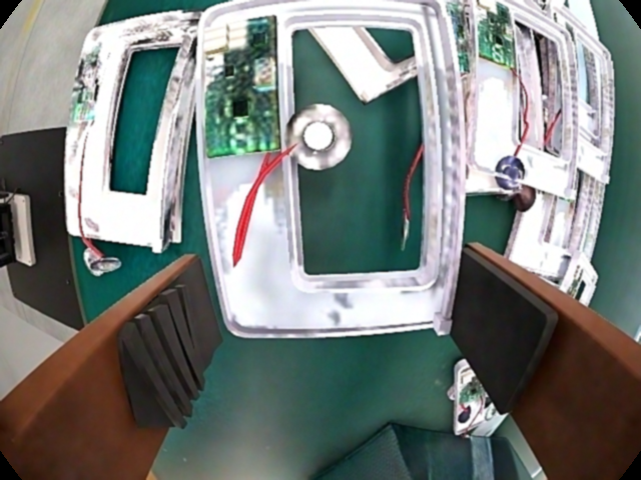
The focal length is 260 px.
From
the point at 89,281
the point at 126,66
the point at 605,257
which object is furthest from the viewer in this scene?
the point at 605,257

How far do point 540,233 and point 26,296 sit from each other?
3.244 ft

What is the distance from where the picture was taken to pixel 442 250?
0.213 ft

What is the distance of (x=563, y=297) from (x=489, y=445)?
0.237 meters

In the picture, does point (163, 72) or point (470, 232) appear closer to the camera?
point (163, 72)

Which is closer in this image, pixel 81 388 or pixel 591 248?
pixel 81 388

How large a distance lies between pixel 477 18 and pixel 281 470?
307 millimetres

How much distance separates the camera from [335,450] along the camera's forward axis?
0.147 metres

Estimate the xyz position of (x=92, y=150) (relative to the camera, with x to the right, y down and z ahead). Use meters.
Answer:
(-0.094, -0.037, 0.076)

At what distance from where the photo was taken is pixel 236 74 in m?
0.053

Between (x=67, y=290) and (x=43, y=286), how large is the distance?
113mm

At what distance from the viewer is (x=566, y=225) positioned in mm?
113

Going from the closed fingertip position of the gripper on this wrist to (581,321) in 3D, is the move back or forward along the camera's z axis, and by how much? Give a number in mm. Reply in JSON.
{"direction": "back", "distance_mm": 43}

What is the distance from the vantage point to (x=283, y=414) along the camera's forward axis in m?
0.132

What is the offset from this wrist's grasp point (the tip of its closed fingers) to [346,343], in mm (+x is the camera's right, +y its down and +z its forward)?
(9, 34, 52)

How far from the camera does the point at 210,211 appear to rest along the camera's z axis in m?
0.062

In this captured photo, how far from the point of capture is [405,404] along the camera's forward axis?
0.450ft

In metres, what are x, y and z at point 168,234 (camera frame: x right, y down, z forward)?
(-0.059, -0.002, 0.091)

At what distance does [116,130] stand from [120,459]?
0.394ft

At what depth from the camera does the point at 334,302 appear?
7.0 cm

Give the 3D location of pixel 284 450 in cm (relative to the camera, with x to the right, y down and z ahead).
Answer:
(-2.5, 14.8, 14.3)

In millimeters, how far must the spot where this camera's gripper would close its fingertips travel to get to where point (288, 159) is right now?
37

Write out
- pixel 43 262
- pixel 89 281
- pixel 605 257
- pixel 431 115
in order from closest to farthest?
pixel 431 115 → pixel 89 281 → pixel 605 257 → pixel 43 262

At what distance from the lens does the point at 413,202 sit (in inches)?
4.11

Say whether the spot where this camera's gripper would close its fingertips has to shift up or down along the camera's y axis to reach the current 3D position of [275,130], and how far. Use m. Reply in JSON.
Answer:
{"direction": "up", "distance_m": 0.040}

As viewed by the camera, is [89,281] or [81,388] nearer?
[81,388]

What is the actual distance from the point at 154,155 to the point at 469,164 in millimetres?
118
